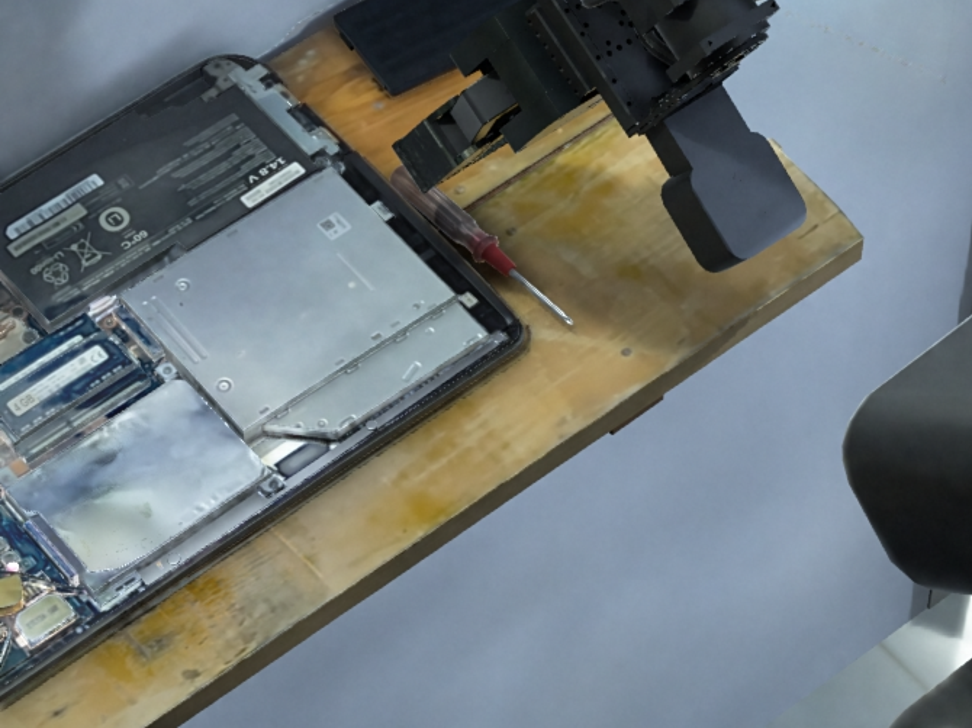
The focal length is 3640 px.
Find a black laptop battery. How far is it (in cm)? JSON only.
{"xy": [167, 199], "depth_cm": 178.8}
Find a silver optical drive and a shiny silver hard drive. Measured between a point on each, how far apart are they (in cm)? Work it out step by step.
Silver optical drive: at (354, 287), depth ≈ 175.6 cm
Shiny silver hard drive: at (76, 503), depth ≈ 168.7 cm
Gap in the image plane ≈ 15.9 cm
Depth gap = 175.6 − 168.7 = 6.9 cm
Distance = √(gap in the image plane² + depth gap²) = √(15.9² + 6.9²) = 17.3 cm
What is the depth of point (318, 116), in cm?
182.9
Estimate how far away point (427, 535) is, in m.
1.698
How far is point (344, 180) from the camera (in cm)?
180.8
